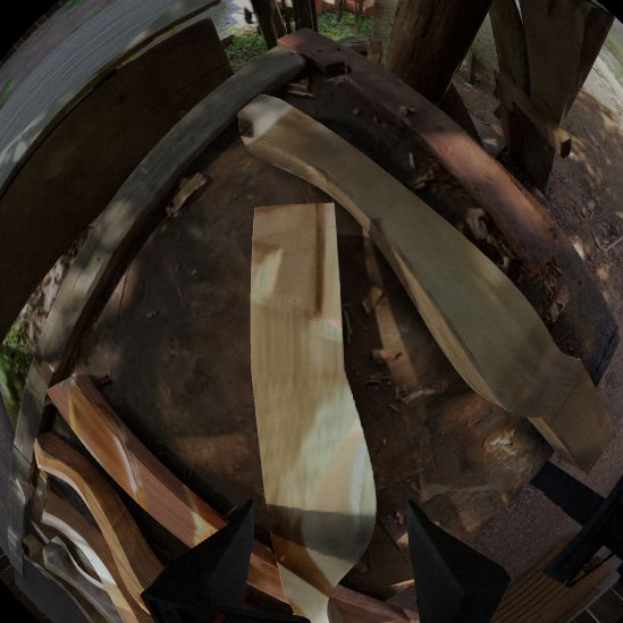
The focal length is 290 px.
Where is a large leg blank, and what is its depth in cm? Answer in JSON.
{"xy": [284, 351], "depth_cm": 15.2}
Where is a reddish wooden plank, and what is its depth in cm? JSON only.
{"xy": [78, 402], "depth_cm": 19.1}
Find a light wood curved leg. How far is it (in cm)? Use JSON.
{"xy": [557, 385], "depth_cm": 15.9}
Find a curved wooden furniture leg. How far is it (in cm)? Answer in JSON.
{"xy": [117, 520], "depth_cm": 19.1}
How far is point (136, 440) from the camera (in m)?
0.208
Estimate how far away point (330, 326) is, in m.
0.152
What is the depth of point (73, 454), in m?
0.206
